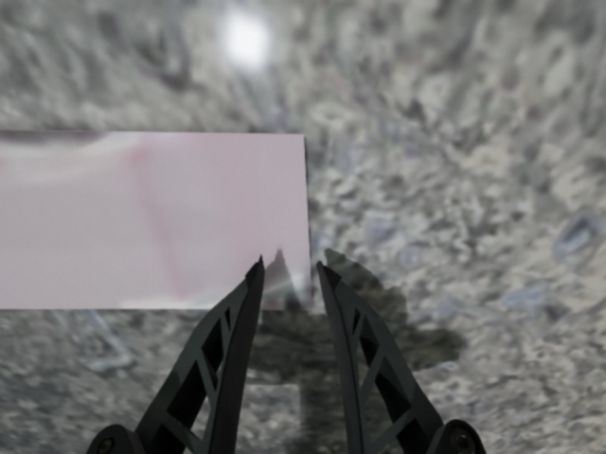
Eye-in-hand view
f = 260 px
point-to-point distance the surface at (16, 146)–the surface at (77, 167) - 0.027 m
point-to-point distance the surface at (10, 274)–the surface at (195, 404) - 0.150 m
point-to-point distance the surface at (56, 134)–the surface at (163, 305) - 0.101 m
